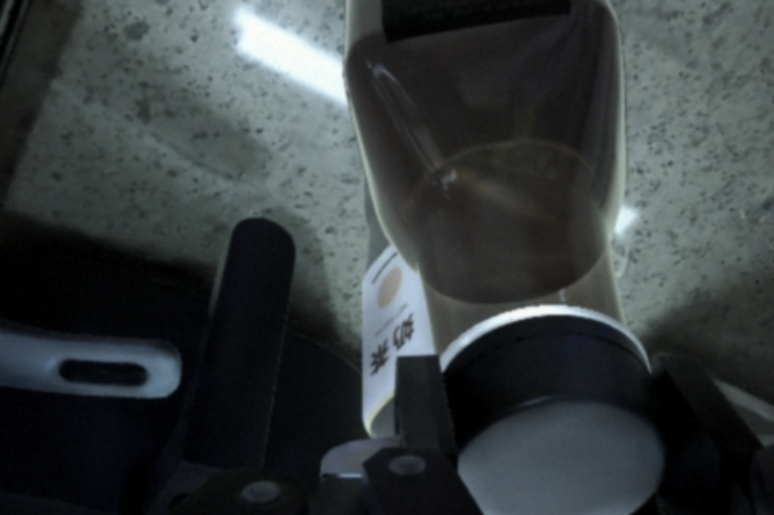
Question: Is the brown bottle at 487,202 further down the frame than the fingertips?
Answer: no

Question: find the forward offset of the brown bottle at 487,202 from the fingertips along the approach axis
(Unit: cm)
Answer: approx. 2.4 centimeters

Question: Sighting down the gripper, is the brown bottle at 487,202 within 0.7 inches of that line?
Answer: no

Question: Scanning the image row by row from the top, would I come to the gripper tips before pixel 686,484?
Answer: yes

